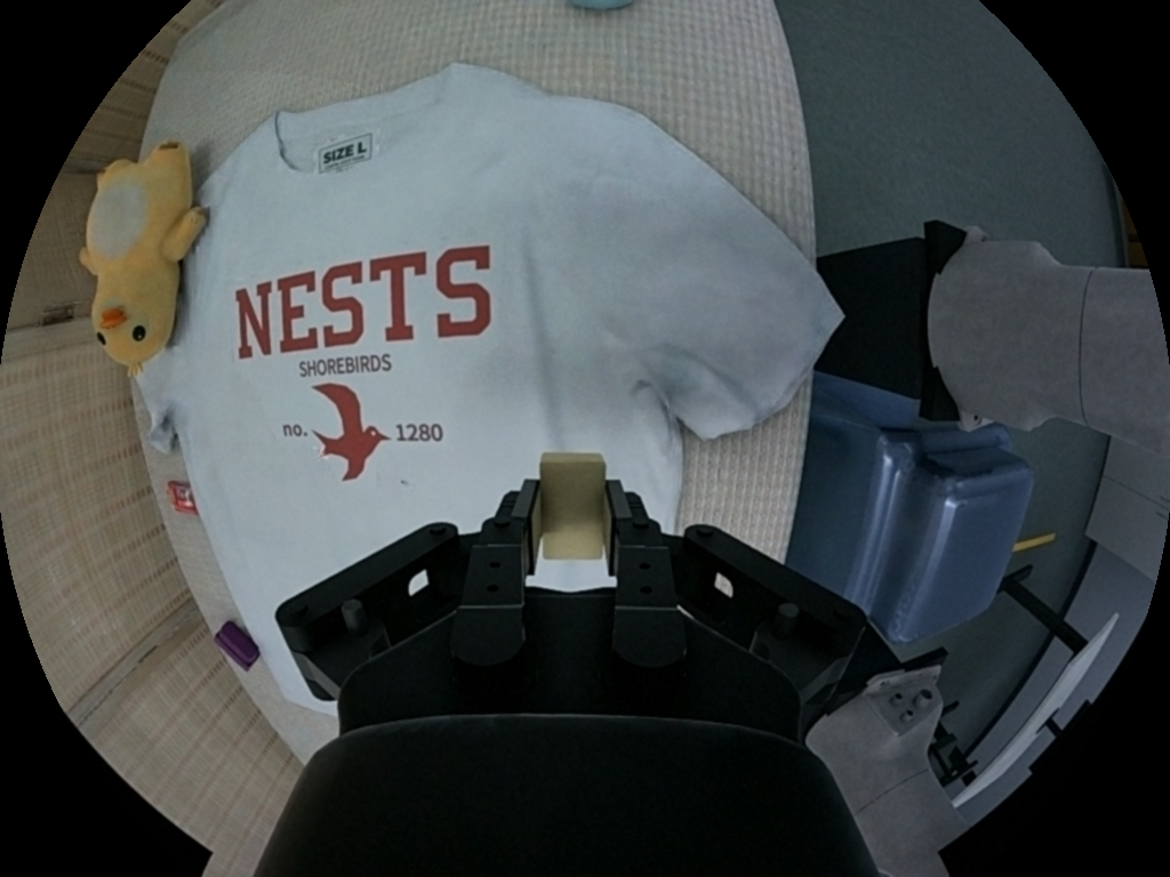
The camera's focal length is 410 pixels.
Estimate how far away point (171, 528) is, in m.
0.311
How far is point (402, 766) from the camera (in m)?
0.022
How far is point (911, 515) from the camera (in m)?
0.312
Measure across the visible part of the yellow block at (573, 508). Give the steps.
Real span ≈ 4.4 cm
Endpoints: (573, 452), (573, 560)
Span in the image = 560 - 452 = 108 px
